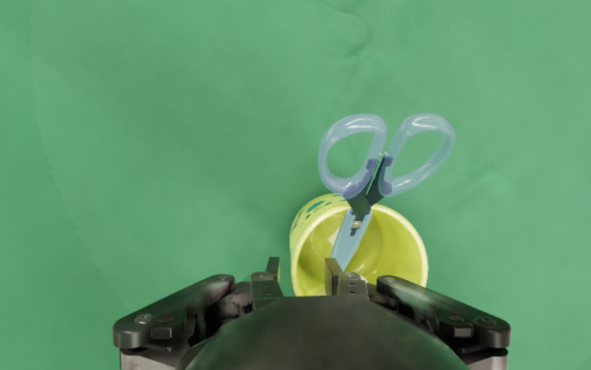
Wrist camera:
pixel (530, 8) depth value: 28.7 centimeters
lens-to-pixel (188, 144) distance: 28.0 centimeters
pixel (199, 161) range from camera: 28.1 centimeters
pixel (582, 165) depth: 29.6 centimeters
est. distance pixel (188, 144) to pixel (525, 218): 31.8 centimeters
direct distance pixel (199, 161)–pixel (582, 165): 35.2 centimeters
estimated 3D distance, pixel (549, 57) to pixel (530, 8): 4.7 centimeters
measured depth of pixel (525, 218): 29.7 centimeters
